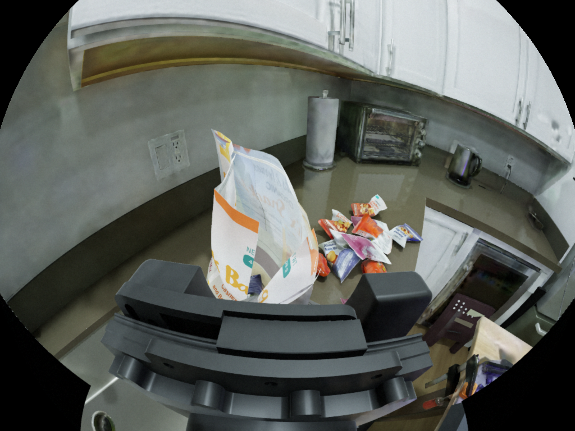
Which is closer to where the photo was taken from, the big packet at (239, 248) or the dark maroon panel at (455, 324)?
=> the big packet
If you stretched a string from the dark maroon panel at (455, 324) straight to the paper towel roll at (321, 128), how long would it be?
=> Straight line: 1321 millimeters.
Please report the distance between the lens and the toaster oven at (367, 141).
=> Somewhere near 897 millimeters.
Determine whether pixel (240, 163) or pixel (440, 96) is closer to the camera.
=> Pixel (240, 163) is nearer.
For this image, determine the depth of the paper towel roll at (321, 128).
=> It's about 764 millimeters away.
the depth at pixel (182, 221)?
=> 555 millimeters.
From the camera's point of view, which is nearer: pixel (306, 85) or pixel (104, 188)?
=> Pixel (104, 188) is closest.
In this image, is pixel (76, 299) over 170 millimeters away from the camera? Answer yes or no.
=> yes
